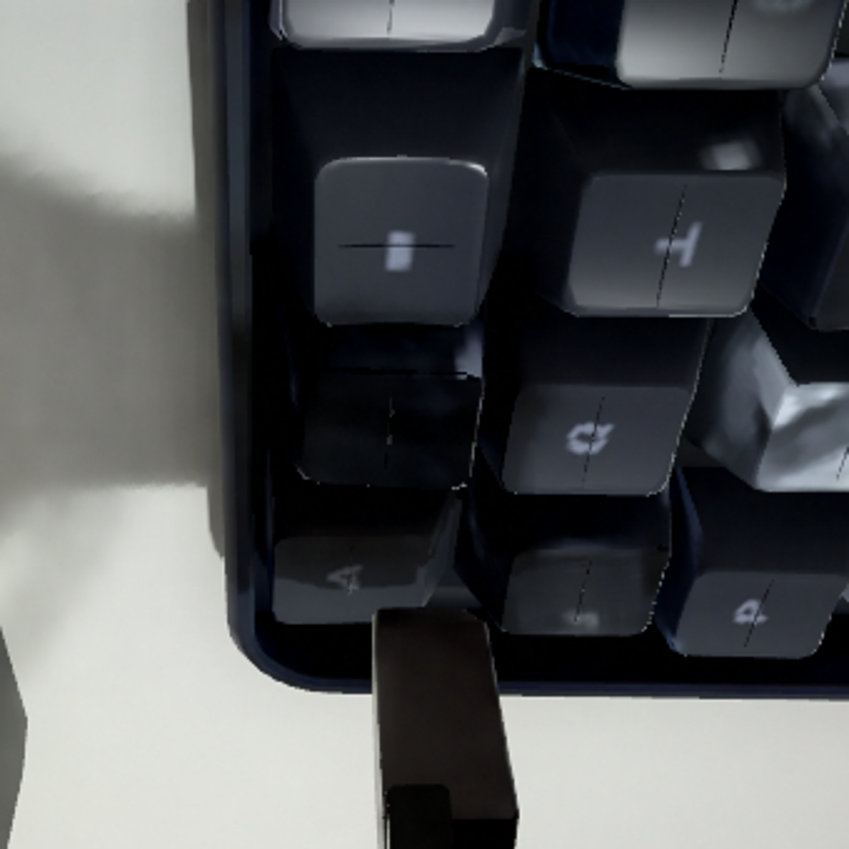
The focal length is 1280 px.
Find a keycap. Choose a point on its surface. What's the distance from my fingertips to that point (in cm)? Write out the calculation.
Where the fingertips would meet: at (192, 670), depth ≈ 9.9 cm
Keycap: at (415, 225), depth ≈ 8.9 cm
Forward = object depth - fingertip depth = 8.9 - 9.9 = -1.0 cm
Right of the fingertips ≈ 1.7 cm
Down from the fingertips ≈ -3.3 cm
Total distance = sqrt(forward^2 + right^2 + down^2) = sqrt((-1.0)^2 + 1.7^2 + (-3.3)^2) = 3.8 cm
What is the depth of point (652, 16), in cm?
7.9
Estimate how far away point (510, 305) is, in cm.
10.2
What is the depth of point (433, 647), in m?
0.090
